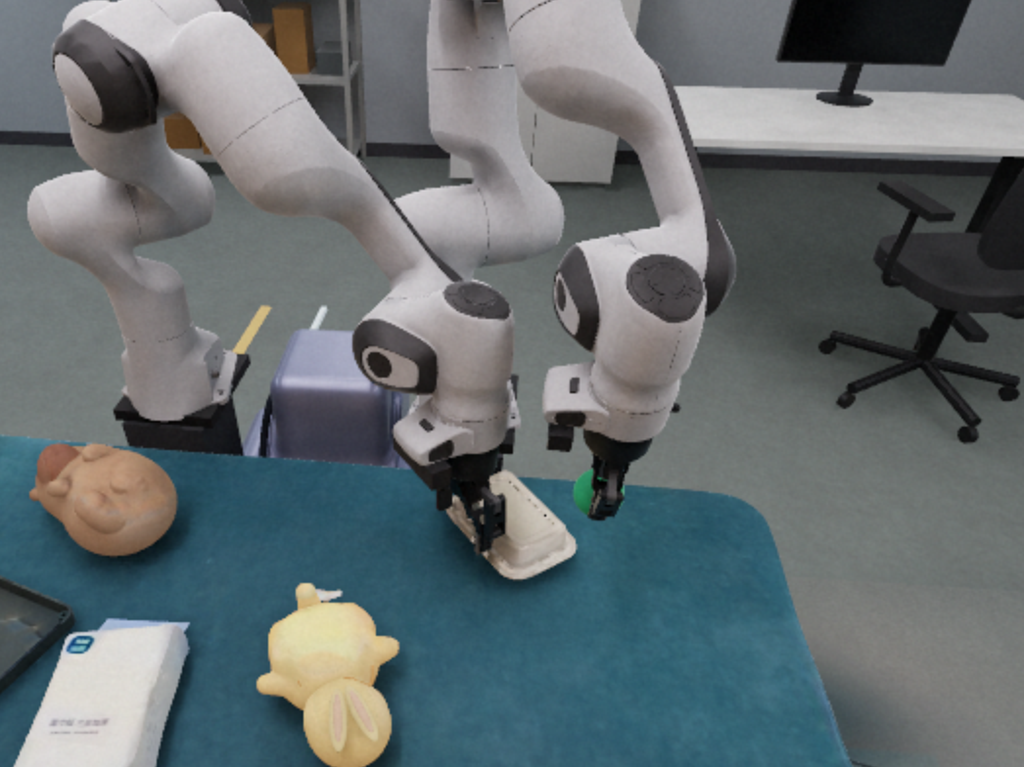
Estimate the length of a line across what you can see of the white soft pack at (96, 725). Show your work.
Physical size ≈ 12.8 cm
Edge pixels: (41, 703), (158, 751)
Size in the image = sqrt((158 - 41)^2 + (751 - 703)^2) = 126 px
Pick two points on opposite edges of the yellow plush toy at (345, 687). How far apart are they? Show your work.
Physical size ≈ 17.6 cm
Edge pixels: (276, 622), (391, 730)
Size in the image = sqrt((391 - 276)^2 + (730 - 622)^2) = 158 px
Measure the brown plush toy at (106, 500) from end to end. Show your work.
Physical size ≈ 19.3 cm
Edge pixels: (35, 482), (173, 517)
Size in the image = sqrt((173 - 35)^2 + (517 - 482)^2) = 142 px
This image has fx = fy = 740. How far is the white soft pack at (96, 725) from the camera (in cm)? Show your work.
Distance from the camera = focal length * physical size / size in the image = 740 * 12.8 / 126 = 75.2 cm
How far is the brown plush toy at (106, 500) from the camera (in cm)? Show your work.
Distance from the camera = focal length * physical size / size in the image = 740 * 19.3 / 142 = 100.6 cm
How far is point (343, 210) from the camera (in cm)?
81.4
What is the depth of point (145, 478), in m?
0.965
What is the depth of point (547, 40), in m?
0.683
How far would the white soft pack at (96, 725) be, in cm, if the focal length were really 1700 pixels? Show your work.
Distance from the camera = focal length * physical size / size in the image = 1700 * 12.8 / 126 = 172.7 cm
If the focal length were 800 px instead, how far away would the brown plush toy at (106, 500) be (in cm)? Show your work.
Distance from the camera = focal length * physical size / size in the image = 800 * 19.3 / 142 = 108.7 cm
